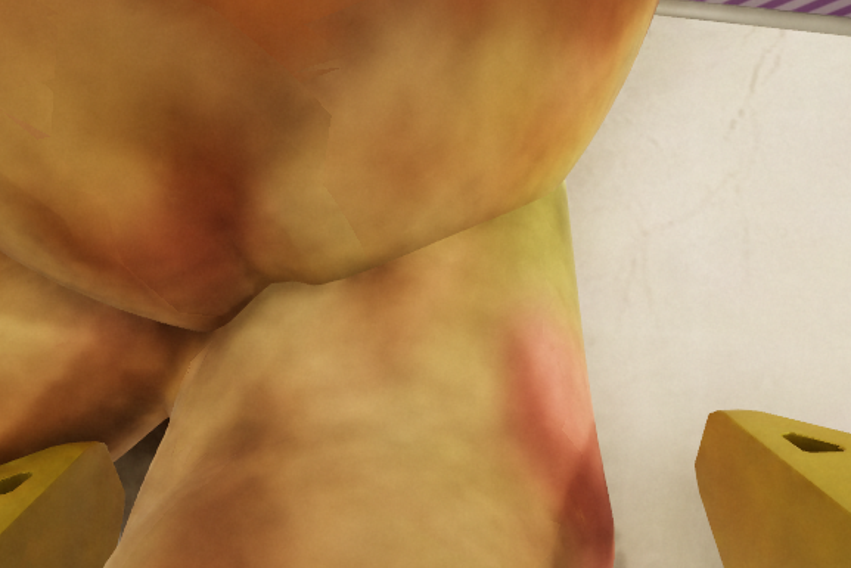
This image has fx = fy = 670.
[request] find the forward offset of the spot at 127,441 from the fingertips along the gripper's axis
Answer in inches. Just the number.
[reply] 0.3
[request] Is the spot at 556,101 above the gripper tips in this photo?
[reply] yes
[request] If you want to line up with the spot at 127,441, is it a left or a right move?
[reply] left
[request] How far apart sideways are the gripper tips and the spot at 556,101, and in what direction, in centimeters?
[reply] right by 2.0
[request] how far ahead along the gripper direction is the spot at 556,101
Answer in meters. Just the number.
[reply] 0.016
